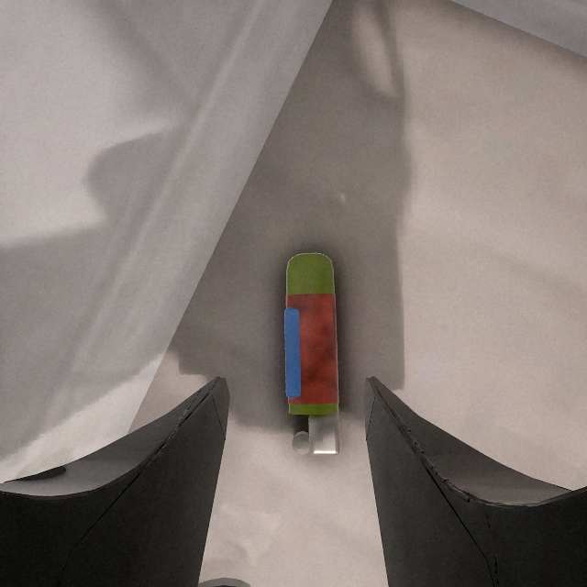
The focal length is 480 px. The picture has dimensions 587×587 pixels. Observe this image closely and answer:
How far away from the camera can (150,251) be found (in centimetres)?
16.5

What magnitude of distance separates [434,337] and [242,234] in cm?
9.3

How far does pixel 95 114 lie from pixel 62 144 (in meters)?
0.012

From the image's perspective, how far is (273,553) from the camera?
19.3 cm

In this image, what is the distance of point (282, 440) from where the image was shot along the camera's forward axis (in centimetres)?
19.8

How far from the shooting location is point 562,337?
0.190 m

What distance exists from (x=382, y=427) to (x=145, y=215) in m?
0.098

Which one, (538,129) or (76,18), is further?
(538,129)

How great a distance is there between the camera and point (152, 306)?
0.181 metres

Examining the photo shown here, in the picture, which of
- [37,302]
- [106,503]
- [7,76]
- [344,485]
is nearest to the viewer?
[106,503]

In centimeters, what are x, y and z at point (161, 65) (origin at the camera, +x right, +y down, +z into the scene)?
(-3.7, -6.3, 13.2)

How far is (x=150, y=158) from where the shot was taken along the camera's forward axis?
144 mm

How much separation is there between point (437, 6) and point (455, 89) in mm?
39

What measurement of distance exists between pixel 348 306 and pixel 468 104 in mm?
101

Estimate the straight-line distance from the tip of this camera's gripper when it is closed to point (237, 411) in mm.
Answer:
69

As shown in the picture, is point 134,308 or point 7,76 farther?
point 134,308

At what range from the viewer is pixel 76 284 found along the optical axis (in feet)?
0.450

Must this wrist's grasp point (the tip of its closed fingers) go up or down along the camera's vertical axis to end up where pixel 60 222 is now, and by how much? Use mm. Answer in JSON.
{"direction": "up", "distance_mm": 42}

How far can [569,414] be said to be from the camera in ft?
0.612

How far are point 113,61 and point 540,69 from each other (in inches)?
6.93

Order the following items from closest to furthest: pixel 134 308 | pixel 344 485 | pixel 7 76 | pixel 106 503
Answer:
1. pixel 106 503
2. pixel 7 76
3. pixel 134 308
4. pixel 344 485

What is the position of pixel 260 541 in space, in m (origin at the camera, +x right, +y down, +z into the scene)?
(-0.014, 0.101, 0.194)

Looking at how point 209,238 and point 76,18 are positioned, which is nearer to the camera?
point 76,18

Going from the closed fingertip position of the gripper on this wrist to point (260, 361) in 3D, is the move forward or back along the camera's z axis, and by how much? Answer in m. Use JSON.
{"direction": "forward", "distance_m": 0.060}

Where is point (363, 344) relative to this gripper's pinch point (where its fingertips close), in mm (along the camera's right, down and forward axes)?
(29, -2, 56)

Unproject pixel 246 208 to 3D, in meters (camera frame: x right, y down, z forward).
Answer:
(-0.021, -0.037, 0.210)

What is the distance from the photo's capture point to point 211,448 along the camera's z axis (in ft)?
0.412
